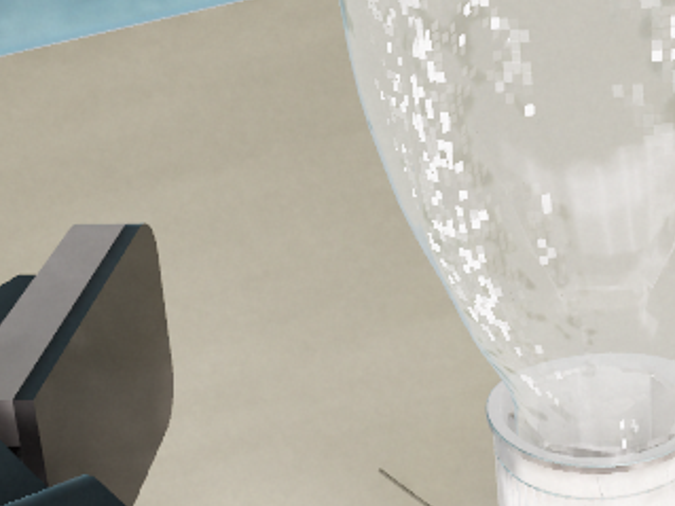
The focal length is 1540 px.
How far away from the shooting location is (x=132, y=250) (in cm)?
14.4

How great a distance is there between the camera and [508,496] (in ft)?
0.734

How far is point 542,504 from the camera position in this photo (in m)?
0.218

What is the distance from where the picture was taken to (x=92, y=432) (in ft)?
0.432

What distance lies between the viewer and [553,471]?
0.702ft

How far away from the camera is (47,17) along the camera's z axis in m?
0.240

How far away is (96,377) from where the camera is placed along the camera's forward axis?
0.436 feet

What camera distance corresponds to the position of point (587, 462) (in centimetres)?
21.1
